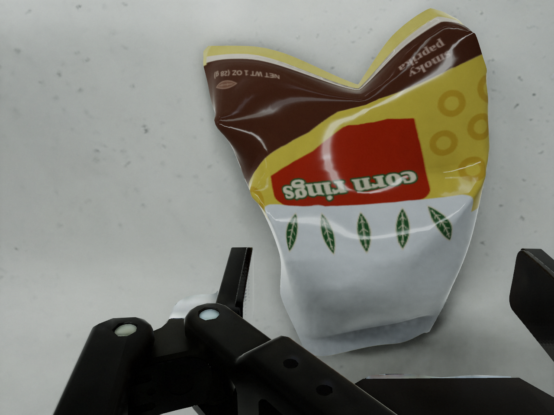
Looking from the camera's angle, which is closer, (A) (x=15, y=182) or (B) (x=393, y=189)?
(B) (x=393, y=189)

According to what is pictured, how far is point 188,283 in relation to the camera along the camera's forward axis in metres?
0.23

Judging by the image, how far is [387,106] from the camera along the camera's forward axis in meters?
0.18

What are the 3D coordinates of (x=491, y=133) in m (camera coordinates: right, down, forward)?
(0.099, -0.034, 0.220)

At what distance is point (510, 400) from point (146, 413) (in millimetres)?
77

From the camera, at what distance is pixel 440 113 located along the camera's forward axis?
17.4cm

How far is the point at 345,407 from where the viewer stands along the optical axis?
0.08 m

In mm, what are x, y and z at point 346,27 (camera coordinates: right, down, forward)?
(32, -81, 216)

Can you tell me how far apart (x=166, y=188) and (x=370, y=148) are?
3.93 inches

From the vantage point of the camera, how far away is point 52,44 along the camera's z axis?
0.22 m

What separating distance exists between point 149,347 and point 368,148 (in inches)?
4.35

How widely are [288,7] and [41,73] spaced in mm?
118

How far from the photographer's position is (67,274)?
0.23 m

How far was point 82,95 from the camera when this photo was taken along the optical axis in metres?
0.22

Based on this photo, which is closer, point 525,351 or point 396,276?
point 396,276

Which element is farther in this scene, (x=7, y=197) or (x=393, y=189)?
(x=7, y=197)

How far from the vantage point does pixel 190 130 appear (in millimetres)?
223

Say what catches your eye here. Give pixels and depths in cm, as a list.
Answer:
- snack bag (353,159): 18.1 cm
